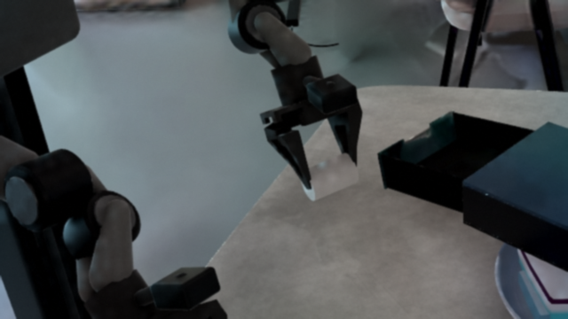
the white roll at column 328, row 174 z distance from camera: 107.0 cm
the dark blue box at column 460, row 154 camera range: 111.9 cm
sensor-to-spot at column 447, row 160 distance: 111.1 cm
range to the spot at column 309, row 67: 104.7 cm
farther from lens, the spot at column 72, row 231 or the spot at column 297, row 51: the spot at column 297, row 51
